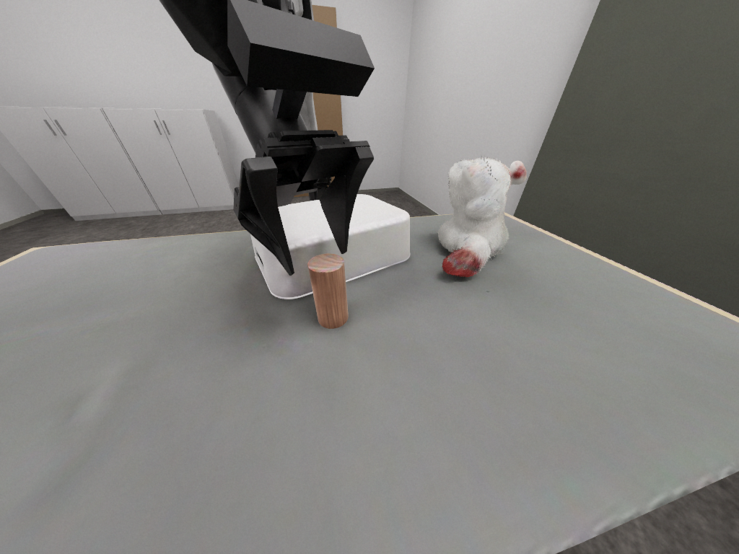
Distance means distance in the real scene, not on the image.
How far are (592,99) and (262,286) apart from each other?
1713 mm

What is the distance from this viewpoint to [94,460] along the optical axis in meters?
0.184

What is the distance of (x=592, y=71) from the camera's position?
105.5 cm

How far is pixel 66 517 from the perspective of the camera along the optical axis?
0.518 feet

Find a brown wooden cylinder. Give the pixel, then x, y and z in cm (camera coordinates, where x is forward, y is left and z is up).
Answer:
[334,300], at (27.3, 4.4, -3.0)

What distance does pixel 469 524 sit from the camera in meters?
0.156

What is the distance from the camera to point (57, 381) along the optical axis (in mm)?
240

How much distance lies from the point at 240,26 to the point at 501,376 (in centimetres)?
35.4

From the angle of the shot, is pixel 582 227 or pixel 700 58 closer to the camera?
pixel 700 58

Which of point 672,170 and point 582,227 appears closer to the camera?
point 672,170

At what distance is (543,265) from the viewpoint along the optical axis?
437 millimetres

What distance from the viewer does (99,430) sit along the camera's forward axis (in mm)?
202

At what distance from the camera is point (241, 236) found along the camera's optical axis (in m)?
0.538

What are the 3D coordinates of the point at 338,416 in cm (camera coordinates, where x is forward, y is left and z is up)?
(21.3, 3.0, -13.7)

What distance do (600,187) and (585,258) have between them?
1.028 meters

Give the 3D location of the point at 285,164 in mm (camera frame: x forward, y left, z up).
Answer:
(204, 79, 107)

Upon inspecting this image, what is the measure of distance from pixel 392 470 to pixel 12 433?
350 millimetres

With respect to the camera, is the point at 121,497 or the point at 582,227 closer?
the point at 121,497
